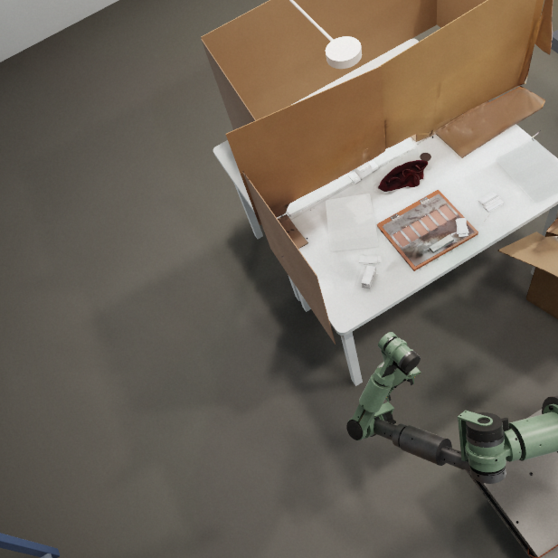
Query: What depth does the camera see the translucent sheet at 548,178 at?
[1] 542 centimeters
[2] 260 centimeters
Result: [2] 260 centimeters
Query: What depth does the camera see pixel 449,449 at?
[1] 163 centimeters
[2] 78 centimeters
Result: [1] 163 centimeters
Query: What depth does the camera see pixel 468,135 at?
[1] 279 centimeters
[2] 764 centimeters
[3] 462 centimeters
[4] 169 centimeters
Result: [1] 279 centimeters
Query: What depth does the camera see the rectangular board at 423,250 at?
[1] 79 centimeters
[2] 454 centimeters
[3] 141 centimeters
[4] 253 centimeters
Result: [4] 253 centimeters
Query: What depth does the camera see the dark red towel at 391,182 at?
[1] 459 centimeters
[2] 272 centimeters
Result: [2] 272 centimeters
